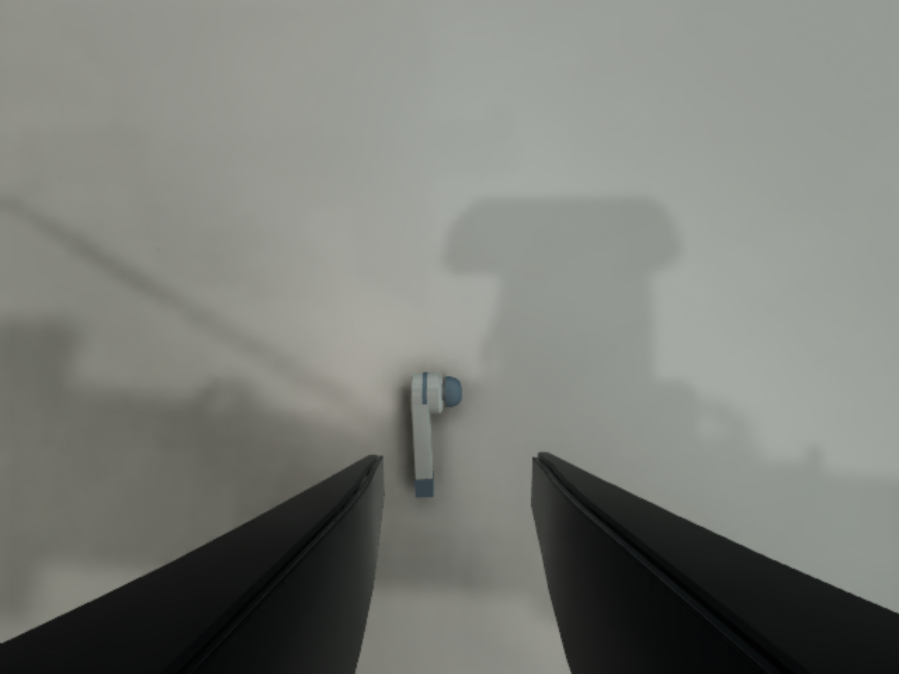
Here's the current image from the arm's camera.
camera to the white wireless earphone @ (420, 400) distance pls
Answer in a sentence.
=> The distance between the camera and the white wireless earphone @ (420, 400) comes out to 5.0 in.
Give the distance from the end effector fingertips to the spot at pixel (794, 395). Answer in a sentence.
=> The separation between the fingertips and the spot at pixel (794, 395) measures 5.4 in.
In the wrist view, how should the gripper be shifted to sit in line with the white wireless earphone @ (420, 400)? Answer in a sentence.
=> For the TCP to aim directly at the white wireless earphone @ (420, 400), the required in-plane correction is 0.5 in left and 0.0 in up.
Measured only along the gripper's pointing direction, how far away from the fingertips is the spot at pixel (670, 395)? Answer in a sentence.
=> In the pointing direction, the distance still to close between the jaws and the spot at pixel (670, 395) is 2.5 in.
camera view, up or down, to get the fingers pointed at the spot at pixel (135, 120)
Answer in a sentence.
=> The gripper, to aim squarely at the spot at pixel (135, 120), must move in the image up.
how far left or right do the fingers have to go to be in line with the spot at pixel (670, 395)
Answer in a sentence.
=> Seen from the wrist camera, the spot at pixel (670, 395) is offset from the fingertips by 3.1 in right.
Relative to the gripper, how far over to the left or right is the spot at pixel (135, 120)? Answer in a sentence.
=> Lining my fingers up with the spot at pixel (135, 120) takes a sideways move of 4.8 in left.
